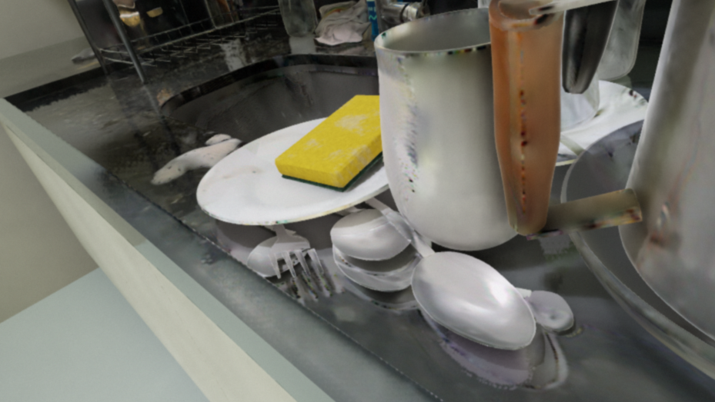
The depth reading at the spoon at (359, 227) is 0.269m.
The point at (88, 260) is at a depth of 1.949m.
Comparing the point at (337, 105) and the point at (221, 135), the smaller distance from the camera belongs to the point at (221, 135).
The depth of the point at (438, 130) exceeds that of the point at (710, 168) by 0.054m.
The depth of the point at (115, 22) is 0.742m.
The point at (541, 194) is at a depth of 0.177m.
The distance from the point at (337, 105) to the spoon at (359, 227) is 0.559m.
